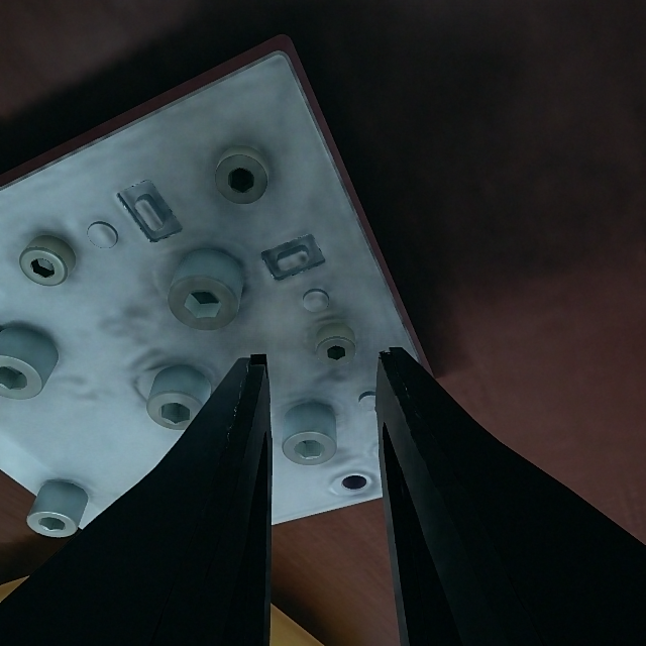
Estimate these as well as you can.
| the large screw at pixel x=314, y=423 / the grey screw at pixel x=39, y=266 distance (inches) | 2.5 |
| the large screw at pixel x=314, y=423 z distance from camera (inches) | 4.6 |
| distance pixel x=317, y=127 to pixel x=431, y=104 (inches) | 1.7 |
| pixel x=370, y=190 camera depth (inches) | 5.0 |
